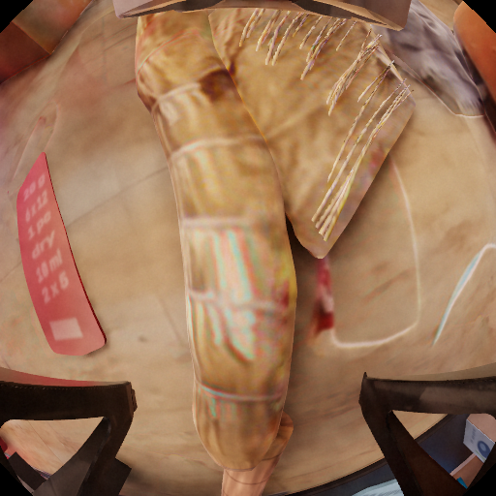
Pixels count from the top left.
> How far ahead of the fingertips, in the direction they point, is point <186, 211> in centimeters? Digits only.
0.6
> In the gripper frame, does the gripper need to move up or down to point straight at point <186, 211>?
up
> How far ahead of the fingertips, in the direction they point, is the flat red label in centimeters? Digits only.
5.0
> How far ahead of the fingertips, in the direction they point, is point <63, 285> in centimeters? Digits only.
5.1
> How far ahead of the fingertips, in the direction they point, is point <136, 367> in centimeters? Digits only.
6.1
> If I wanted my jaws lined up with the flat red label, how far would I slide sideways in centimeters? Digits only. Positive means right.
-13.3
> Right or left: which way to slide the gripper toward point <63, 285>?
left
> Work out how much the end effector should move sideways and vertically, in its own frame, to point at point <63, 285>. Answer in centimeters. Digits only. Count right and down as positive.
(-13.0, -3.5)
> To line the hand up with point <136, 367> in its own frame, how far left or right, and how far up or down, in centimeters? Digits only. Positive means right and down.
(-7.5, 1.8)
